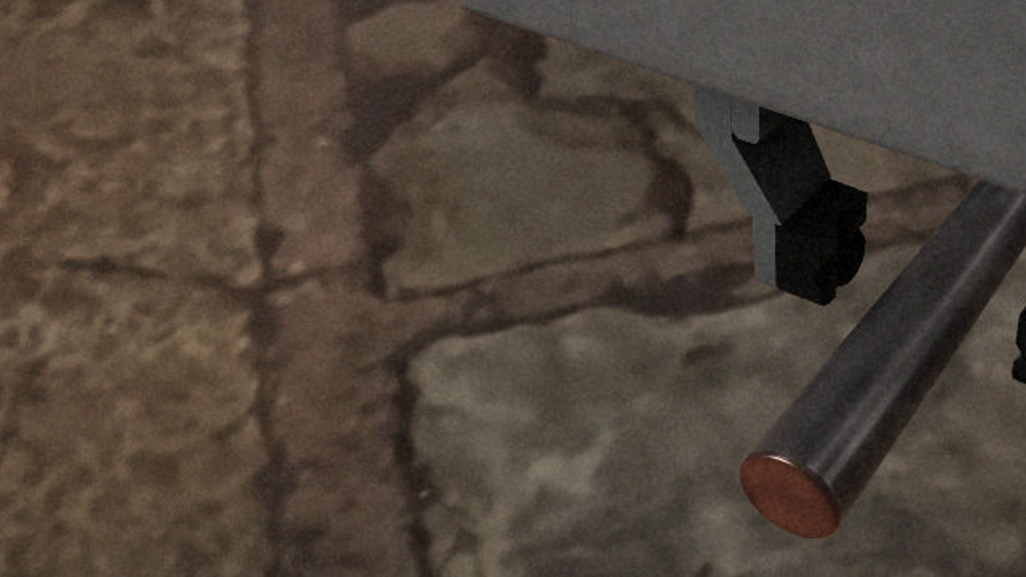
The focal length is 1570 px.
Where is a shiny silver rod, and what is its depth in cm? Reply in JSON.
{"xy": [926, 317], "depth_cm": 27.4}
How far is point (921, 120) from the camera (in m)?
0.243
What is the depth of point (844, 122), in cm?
25.3
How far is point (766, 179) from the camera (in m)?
0.286
